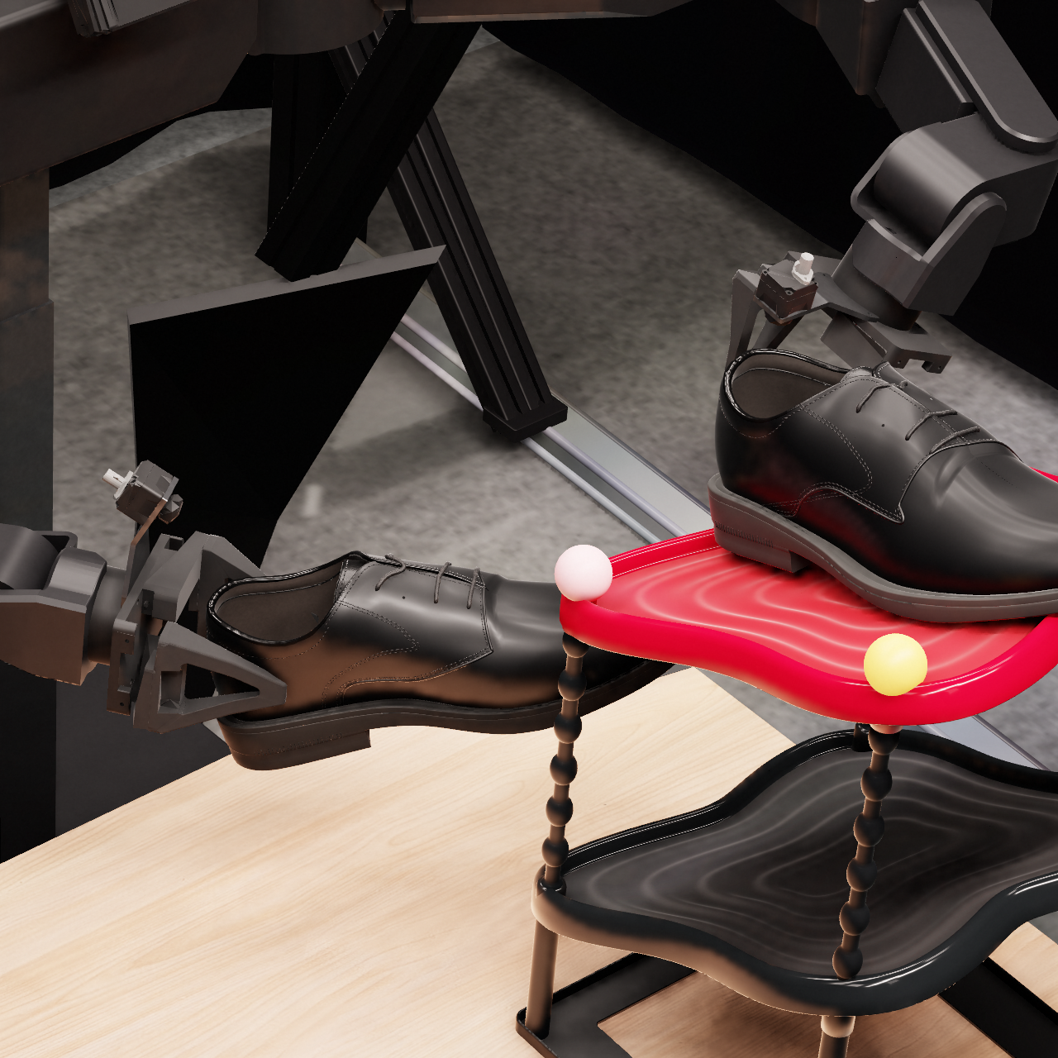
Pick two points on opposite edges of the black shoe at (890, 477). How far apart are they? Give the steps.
True size ~ 12.4 cm
Opposite edges: (875, 605), (903, 377)
Size in pixels = sqrt((903 - 875)**2 + (605 - 377)**2) = 230 px
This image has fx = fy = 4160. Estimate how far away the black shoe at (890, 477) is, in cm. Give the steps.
Depth = focal length * true size / size in pixels = 4160 * 12.4 / 230 = 224.3 cm
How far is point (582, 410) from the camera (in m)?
4.125
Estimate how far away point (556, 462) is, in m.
4.033
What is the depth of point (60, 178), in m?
4.293
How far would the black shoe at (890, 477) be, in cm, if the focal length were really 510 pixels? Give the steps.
Depth = focal length * true size / size in pixels = 510 * 12.4 / 230 = 27.5 cm
